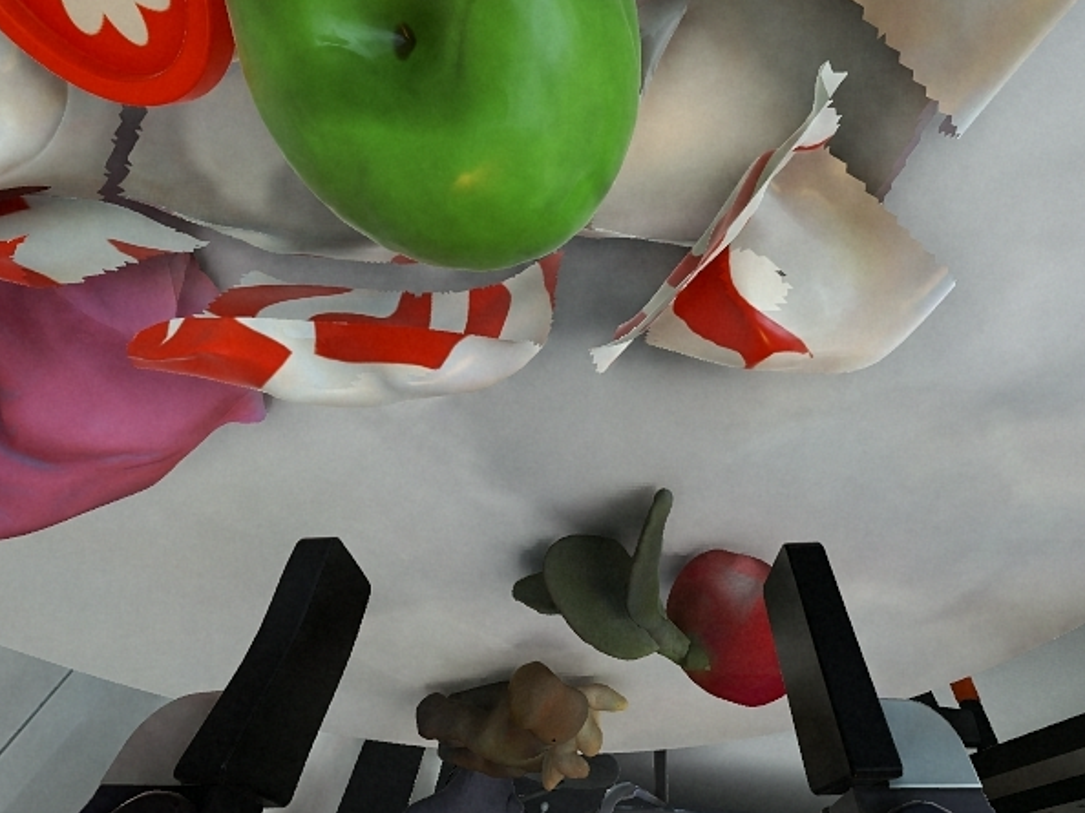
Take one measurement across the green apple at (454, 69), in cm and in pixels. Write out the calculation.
Real span ≈ 6.9 cm
Endpoints: (241, 69), (641, 69)
Apparent span = 641 - 241 = 400 px
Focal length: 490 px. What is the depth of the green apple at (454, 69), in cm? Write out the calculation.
Distance = focal length × real span / apparent span = 490 × 6.9 / 400 = 8.5 cm
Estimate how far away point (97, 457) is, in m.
0.178
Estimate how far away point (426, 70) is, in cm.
8.0
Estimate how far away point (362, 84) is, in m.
0.080
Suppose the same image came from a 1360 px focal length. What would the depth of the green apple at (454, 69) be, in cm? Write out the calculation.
Distance = focal length × real span / apparent span = 1360 × 6.9 / 400 = 23.5 cm
